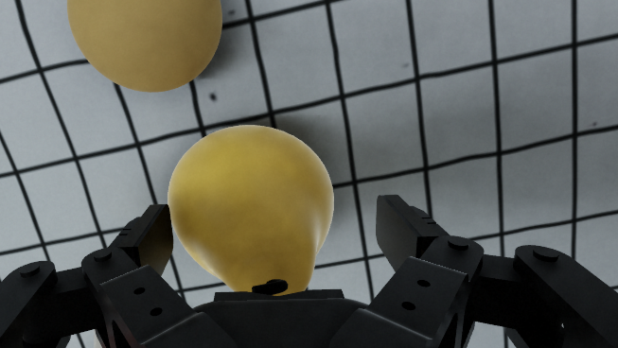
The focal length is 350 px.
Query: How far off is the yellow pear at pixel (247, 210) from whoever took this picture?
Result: 119 mm.
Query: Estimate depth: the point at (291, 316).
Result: 78 mm.
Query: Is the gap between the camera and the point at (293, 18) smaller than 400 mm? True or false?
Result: True.
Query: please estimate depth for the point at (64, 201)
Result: 176 mm.
